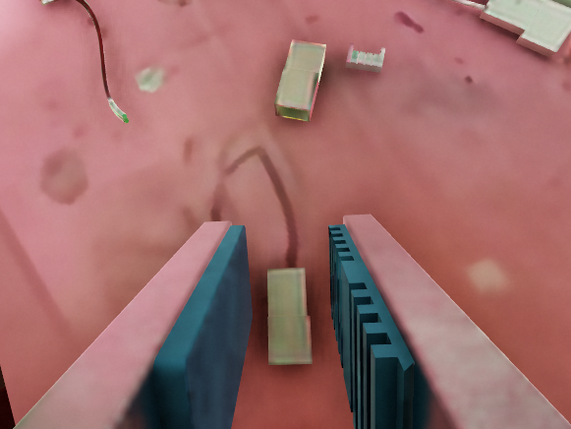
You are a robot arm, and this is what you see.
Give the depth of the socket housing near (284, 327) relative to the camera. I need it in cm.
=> 9.6
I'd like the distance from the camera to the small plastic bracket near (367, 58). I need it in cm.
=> 12.0
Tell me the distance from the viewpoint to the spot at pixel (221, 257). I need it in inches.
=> 2.4
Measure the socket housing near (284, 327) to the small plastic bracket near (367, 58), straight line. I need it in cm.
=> 8.5
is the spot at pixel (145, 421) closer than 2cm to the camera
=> no
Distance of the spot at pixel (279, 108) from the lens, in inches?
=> 4.7
